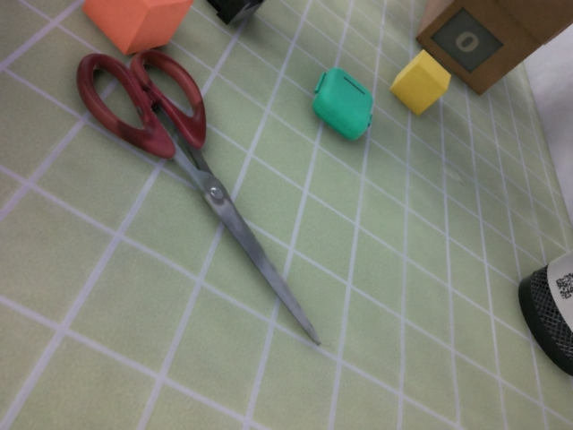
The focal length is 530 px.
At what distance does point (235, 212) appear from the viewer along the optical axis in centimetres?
25.6

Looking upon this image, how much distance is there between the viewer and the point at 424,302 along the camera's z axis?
1.034 feet

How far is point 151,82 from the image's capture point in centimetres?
26.6

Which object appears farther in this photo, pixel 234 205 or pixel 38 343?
pixel 234 205

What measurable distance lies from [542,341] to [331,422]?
0.668 feet

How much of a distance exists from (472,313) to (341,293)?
0.111m

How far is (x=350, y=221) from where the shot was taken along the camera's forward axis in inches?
12.45

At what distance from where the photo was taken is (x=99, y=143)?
238mm

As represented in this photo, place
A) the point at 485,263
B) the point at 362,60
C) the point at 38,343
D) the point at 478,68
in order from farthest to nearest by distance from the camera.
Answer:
the point at 478,68
the point at 362,60
the point at 485,263
the point at 38,343

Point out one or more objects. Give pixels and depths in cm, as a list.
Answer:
- green earphone case (354, 115): 34.9 cm
- yellow block (423, 72): 43.1 cm
- red handled scissors (220, 199): 25.5 cm

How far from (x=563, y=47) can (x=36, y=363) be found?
758 mm

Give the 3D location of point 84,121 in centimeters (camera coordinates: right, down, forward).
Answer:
(-9.2, -4.3, 24.0)

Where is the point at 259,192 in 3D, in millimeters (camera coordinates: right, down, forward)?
(-15, -12, 283)

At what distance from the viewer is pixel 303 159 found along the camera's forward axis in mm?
323

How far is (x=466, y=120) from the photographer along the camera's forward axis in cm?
51.6

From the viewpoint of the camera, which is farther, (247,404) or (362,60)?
(362,60)

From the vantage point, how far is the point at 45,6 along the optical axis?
10.45 inches

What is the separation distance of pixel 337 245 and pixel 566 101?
492mm
